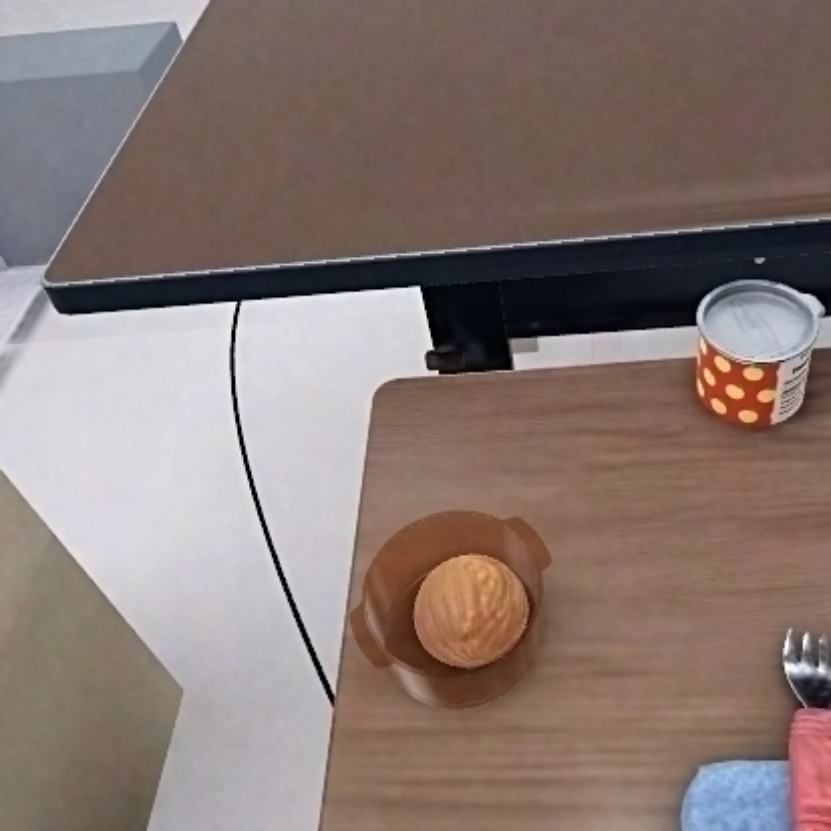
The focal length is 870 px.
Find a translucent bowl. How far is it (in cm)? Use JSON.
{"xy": [425, 552], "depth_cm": 44.7}
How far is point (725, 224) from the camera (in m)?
0.479
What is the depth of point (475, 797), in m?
0.373
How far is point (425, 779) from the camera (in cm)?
38.1
